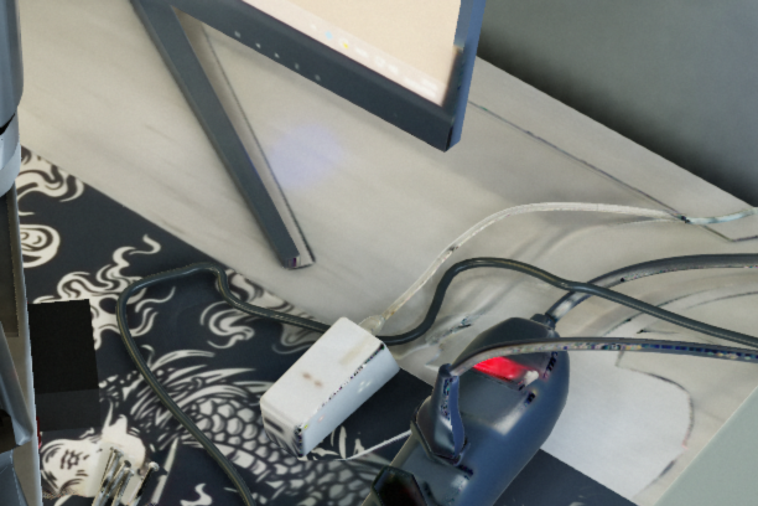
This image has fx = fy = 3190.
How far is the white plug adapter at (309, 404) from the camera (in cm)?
148.6
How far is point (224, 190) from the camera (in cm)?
159.1
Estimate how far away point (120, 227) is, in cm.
157.0
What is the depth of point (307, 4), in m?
1.500
